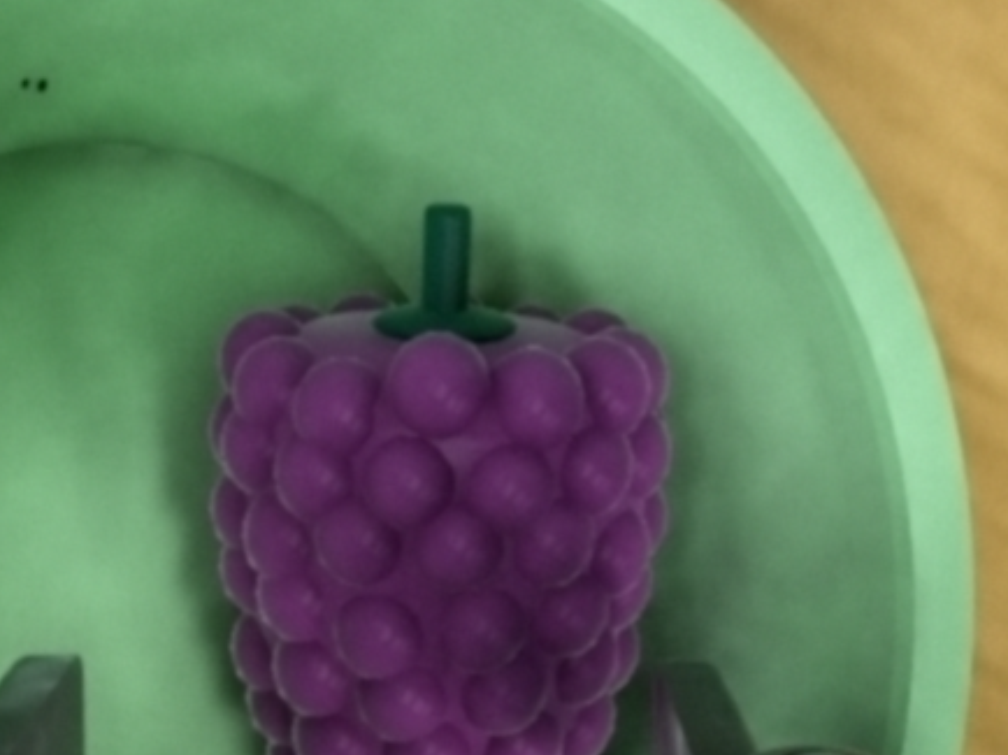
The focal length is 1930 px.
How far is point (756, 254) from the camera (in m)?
0.198
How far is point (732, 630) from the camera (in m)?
0.218
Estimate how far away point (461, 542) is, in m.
0.189
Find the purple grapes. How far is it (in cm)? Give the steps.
Position in the image: (451, 491)
Endpoints: (211, 501), (652, 580)
Apparent size = sqrt((652 - 211)^2 + (580 - 501)^2) = 448 px
Physical size ≈ 4.7 cm
Distance from the camera = focal length * physical size / apparent size = 1930 * 4.7 / 448 = 20.2 cm
